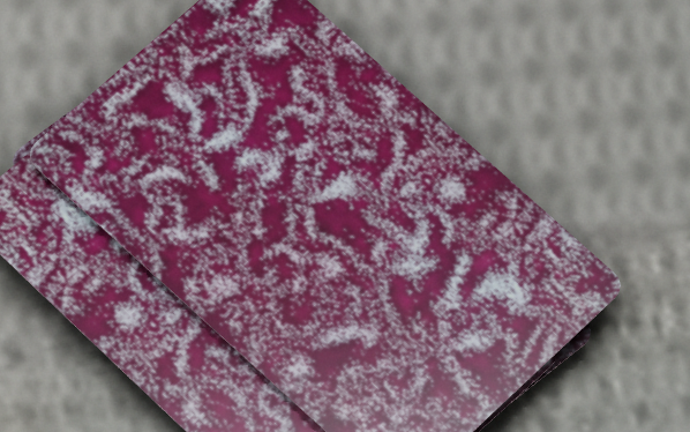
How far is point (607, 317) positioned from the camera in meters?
0.921

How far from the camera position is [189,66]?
3.034 ft

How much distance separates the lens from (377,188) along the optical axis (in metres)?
0.918

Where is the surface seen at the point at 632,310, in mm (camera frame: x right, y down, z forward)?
(48, 16, 922)

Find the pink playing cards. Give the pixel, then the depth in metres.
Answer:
[241, 211], 0.914 metres

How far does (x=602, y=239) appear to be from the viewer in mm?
927

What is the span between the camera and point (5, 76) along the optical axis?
93.1 cm

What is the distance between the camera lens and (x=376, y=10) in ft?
3.096

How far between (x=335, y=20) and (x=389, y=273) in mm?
53

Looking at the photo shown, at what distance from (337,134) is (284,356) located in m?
0.042

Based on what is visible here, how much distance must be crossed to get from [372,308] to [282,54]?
49 millimetres

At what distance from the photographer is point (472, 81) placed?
93.9 centimetres

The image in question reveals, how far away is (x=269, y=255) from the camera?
35.84 inches

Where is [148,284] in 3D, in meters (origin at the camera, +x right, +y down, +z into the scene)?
(-0.032, 0.011, 0.908)
